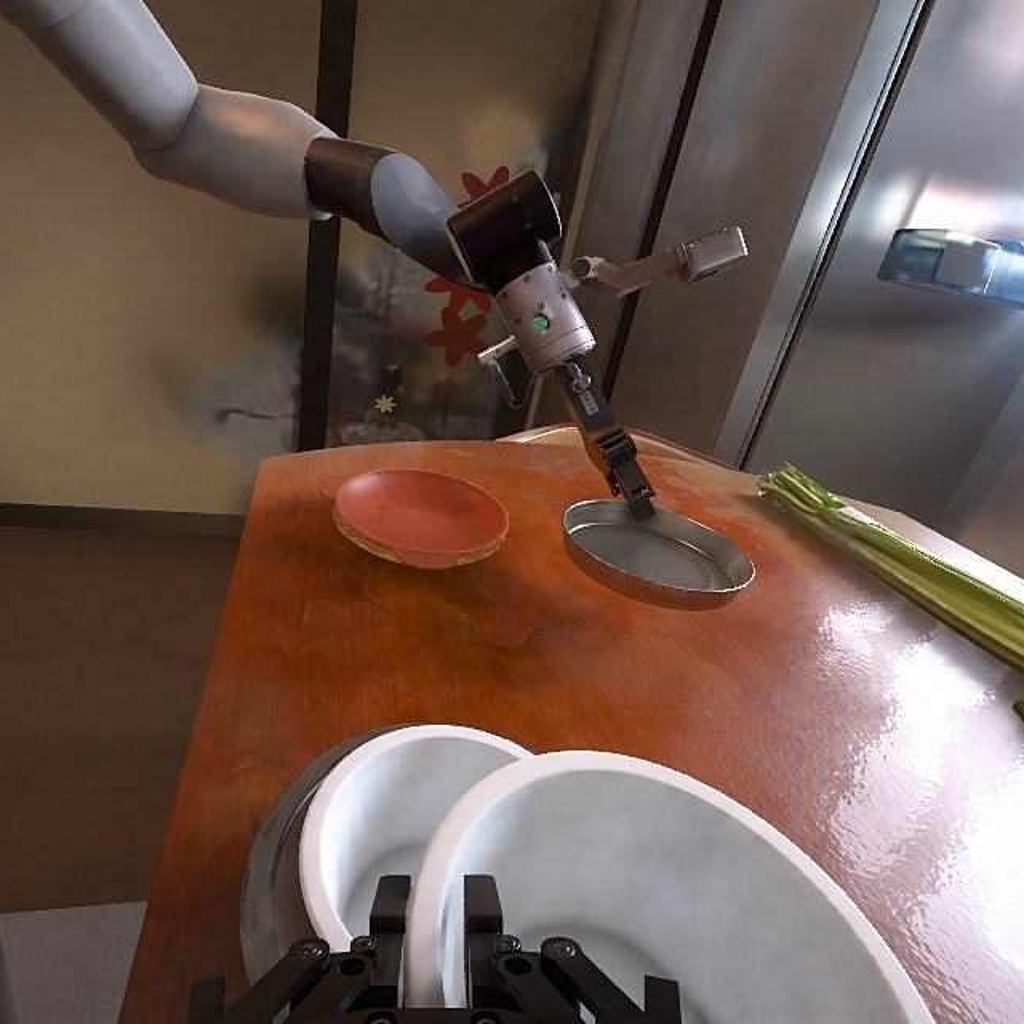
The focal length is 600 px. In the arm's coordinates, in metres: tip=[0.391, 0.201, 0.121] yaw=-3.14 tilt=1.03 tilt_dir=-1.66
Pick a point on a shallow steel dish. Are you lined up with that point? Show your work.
Shallow steel dish: pixel (602, 533)
Going straight down, the gripper lands: below the image
Gap right in the image ≈ 0.141 m
Gap up in the image ≈ 0.349 m
Image right, in the arm's axes = (cos(yaw), sin(yaw)) = (cos(-3.14), sin(-3.14)) = (-1.000, -0.002)
Image up, in the arm's axes = (-sin(yaw), cos(yaw)) = (0.002, -1.000)
Move = gap right * image right + gap up * image up = 0.141 * (-1.000, -0.002) + 0.349 * (0.002, -1.000) = (-0.140, -0.349) m
Target = tip + move = (0.391, 0.201) + (-0.140, -0.349) = (0.251, -0.148) m
Distance to move = sqrt((-0.140)^2 + (-0.349)^2) = 0.376 m
Lined up (within 0.02 m)? 0.376 >= 0.02, so no
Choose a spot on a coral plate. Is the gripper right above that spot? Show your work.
Coral plate: pixel (375, 500)
Going straight down, the gripper lands: below the image
Gap right in the image ≈ -0.050 m
Gap up in the image ≈ 0.432 m
Image right, in the arm's axes = (cos(yaw), sin(yaw)) = (cos(-3.14), sin(-3.14)) = (-1.000, -0.002)
Image up, in the arm's axes = (-sin(yaw), cos(yaw)) = (0.002, -1.000)
Move = gap right * image right + gap up * image up = -0.050 * (-1.000, -0.002) + 0.432 * (0.002, -1.000) = (0.051, -0.432) m
Target = tip + move = (0.391, 0.201) + (0.051, -0.432) = (0.442, -0.231) m
Distance to move = sqrt(0.051^2 + (-0.432)^2) = 0.435 m
Lined up (within 0.02 m)? 0.435 >= 0.02, so no
